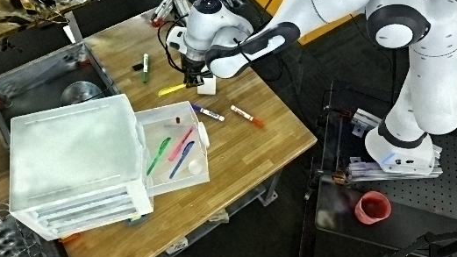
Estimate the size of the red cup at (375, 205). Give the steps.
Physical size ~ 11.0 cm
Endpoints: (360, 221), (385, 196)
Apparent size = sqrt((385 - 360)**2 + (221 - 196)**2) = 35 px
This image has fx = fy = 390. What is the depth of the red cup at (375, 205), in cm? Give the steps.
Distance from the camera = focal length * physical size / apparent size = 390 * 11.0 / 35 = 122.6 cm
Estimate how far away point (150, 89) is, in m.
1.49
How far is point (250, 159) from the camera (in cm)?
133.8
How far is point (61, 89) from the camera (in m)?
1.47
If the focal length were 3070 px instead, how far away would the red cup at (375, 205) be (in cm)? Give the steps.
Distance from the camera = focal length * physical size / apparent size = 3070 * 11.0 / 35 = 964.9 cm
